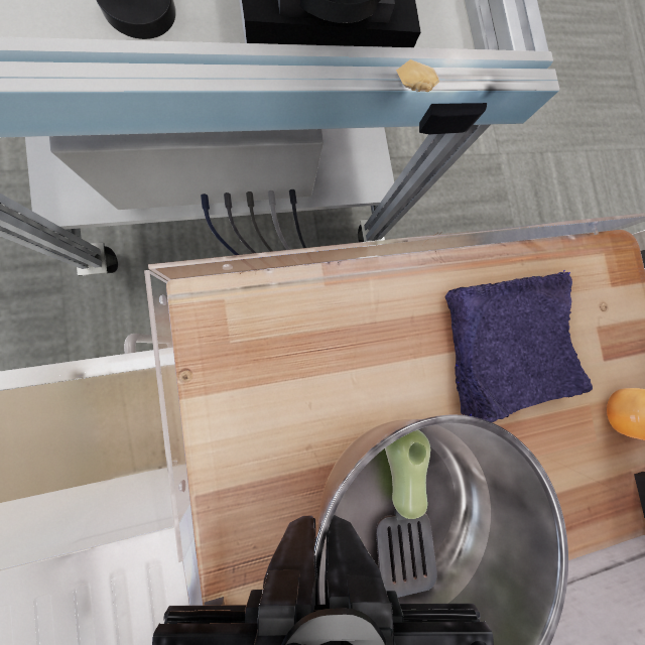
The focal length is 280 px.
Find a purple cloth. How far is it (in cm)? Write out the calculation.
Position in the image: (504, 333)
Opposite edges: (506, 281), (527, 406)
Apparent span = √((527 - 506)² + (406 - 281)²) = 127 px
Physical span ≈ 9.1 cm
Distance from the camera = focal length · physical span / apparent span = 280 · 9.1 / 127 = 20.1 cm
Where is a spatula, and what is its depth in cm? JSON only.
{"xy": [414, 458], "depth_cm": 14.8}
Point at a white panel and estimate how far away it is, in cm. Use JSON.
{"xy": [117, 362], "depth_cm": 24.3}
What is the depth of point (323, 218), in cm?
75.3
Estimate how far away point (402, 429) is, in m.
0.116
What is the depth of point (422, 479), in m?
0.145
